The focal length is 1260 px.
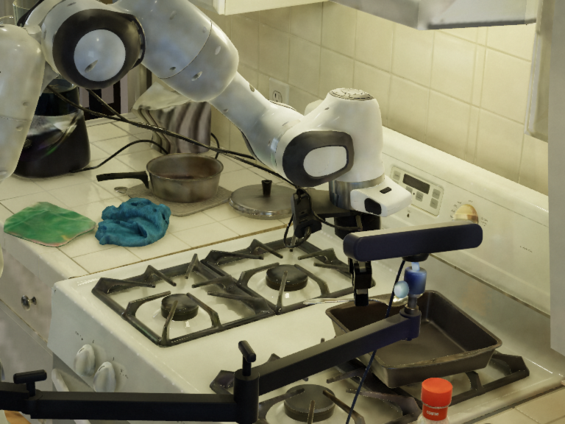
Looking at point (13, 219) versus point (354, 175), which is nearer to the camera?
point (354, 175)

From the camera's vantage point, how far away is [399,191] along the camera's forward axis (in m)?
1.92

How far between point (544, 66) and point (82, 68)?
607 millimetres

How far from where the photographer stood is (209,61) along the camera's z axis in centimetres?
172.4

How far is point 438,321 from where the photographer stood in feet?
6.95

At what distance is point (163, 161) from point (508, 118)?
33.71 inches

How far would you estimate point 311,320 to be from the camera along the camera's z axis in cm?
219.6

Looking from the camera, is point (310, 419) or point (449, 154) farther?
point (449, 154)

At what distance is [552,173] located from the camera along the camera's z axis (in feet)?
5.46

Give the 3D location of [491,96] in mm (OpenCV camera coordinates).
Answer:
(366, -202, 2197)

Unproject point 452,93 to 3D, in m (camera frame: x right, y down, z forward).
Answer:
(0.308, -0.214, 2.279)

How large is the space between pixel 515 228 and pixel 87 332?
0.75m

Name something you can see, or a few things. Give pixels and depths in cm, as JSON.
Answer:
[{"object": "saucepan", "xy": [190, 172], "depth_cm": 275.4}, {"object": "silver pot lid", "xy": [259, 206], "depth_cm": 258.8}, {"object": "burner grate", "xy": [101, 294], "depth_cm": 224.7}, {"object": "green cloth", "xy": [42, 230], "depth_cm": 248.6}]

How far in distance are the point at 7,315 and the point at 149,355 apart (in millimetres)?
706

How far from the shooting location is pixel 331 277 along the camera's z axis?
241.5 centimetres

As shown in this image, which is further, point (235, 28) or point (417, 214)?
point (235, 28)

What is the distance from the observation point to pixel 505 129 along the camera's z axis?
218.7 cm

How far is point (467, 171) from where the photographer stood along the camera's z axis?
2.16m
